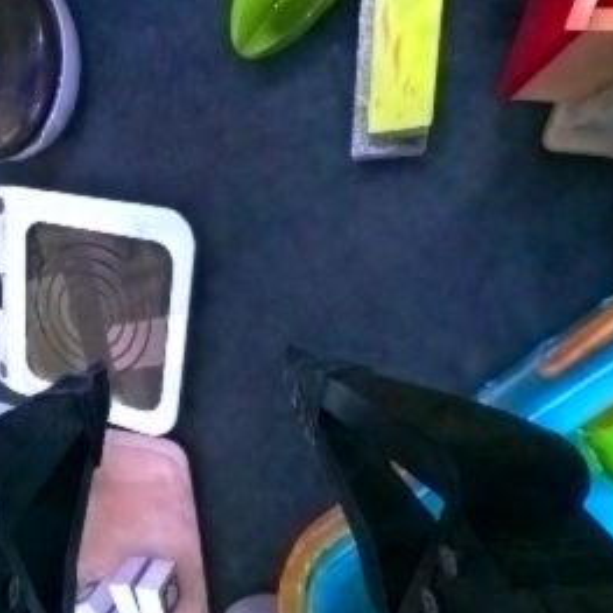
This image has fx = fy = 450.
Depth estimate for the white toy stove located at (92, 299), please. (in inches) Just the number.
11.0
Which is further into the scene, the surface at (409, 439) or the surface at (537, 257)?
surface at (537, 257)
Who's farther from the camera here, the surface at (404, 495) or the yellow block located at (397, 73)?
yellow block located at (397, 73)
The surface at (113, 474) is further than the surface at (565, 96) by how much (inches)? Just the number.
3.2
What depth would a depth sensor at the camera report for the surface at (143, 579) (inches)? Just the number.
12.5
Between the yellow block located at (397, 73) and the white toy stove located at (92, 299), what's the distance (inches)? Just the number.
8.1
What's the 3D distance the surface at (537, 257) to the surface at (409, 439) (inches)? Just the number.
8.7
